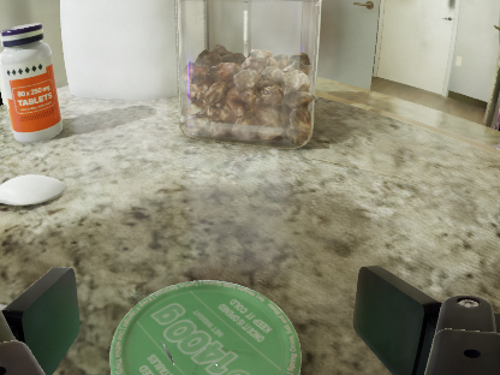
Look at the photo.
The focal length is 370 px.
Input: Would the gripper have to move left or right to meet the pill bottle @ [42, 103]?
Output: Left
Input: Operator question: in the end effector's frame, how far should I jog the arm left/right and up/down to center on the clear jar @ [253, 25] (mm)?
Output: 34 mm right; 137 mm up
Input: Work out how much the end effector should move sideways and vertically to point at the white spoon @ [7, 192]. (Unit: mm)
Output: 134 mm left; 19 mm up
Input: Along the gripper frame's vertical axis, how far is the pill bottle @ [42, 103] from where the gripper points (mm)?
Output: 91 mm up
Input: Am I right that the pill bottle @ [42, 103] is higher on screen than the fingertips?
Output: Yes
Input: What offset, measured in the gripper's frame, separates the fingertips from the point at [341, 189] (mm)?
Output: 94 mm right; 21 mm up; 127 mm forward
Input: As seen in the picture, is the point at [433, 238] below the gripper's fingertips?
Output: No
